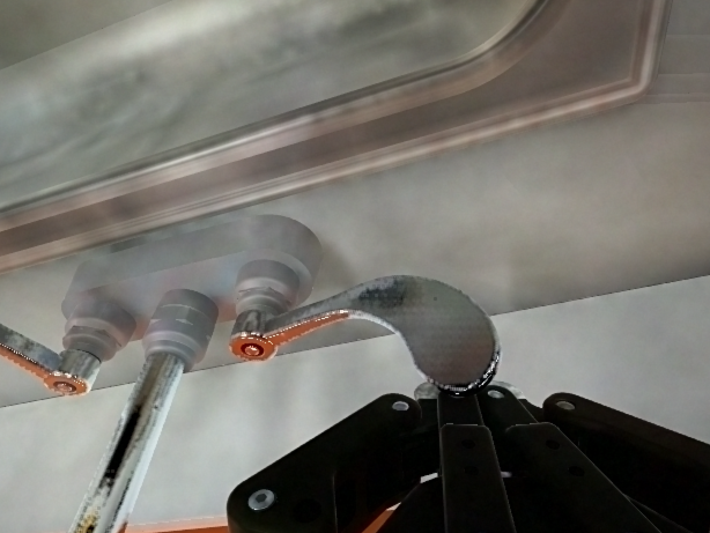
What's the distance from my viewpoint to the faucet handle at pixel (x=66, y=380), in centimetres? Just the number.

19.3

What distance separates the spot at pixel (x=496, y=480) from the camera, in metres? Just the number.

0.080

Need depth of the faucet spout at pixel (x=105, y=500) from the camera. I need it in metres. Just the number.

0.145

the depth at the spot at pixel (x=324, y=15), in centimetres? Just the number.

23.1

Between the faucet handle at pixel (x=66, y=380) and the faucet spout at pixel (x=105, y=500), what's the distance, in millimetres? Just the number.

75

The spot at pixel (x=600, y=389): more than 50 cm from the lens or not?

No

